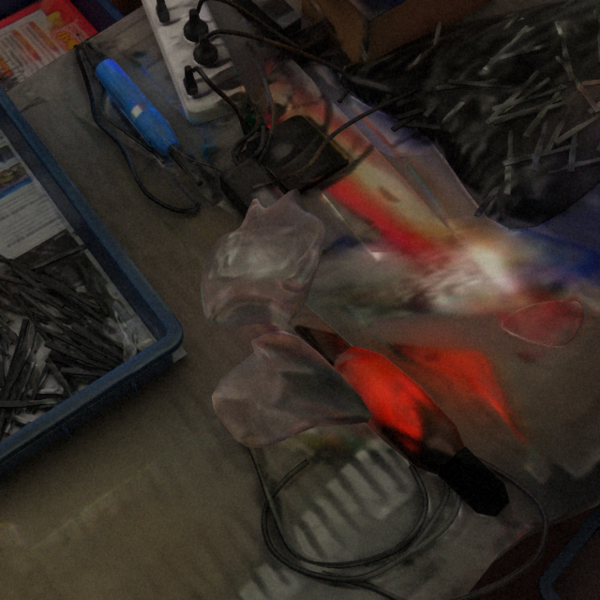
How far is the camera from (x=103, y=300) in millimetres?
1023

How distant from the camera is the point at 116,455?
946 millimetres

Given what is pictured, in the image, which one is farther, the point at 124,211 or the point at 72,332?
the point at 124,211

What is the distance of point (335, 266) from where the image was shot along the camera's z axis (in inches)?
41.46

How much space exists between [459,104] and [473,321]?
0.271m

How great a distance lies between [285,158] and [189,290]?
0.652 feet

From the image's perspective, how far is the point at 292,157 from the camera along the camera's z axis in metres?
1.110

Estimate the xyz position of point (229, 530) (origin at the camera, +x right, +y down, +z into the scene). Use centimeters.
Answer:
(-6.8, 22.0, 90.6)

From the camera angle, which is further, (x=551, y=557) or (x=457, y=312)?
(x=551, y=557)

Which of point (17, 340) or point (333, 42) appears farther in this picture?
point (333, 42)

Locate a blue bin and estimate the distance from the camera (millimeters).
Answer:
(154, 321), 957 millimeters

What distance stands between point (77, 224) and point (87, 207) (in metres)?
0.042

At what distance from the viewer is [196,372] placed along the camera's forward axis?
990mm

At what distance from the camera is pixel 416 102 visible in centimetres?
112.6

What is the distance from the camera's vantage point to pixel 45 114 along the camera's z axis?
45.63 inches

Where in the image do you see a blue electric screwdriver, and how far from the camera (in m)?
[139,105], 1.123 m

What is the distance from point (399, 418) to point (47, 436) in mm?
344

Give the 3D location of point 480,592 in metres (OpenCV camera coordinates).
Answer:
(0.164, 0.265, 0.861)

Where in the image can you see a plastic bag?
[279,274]

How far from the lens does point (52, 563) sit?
893 millimetres
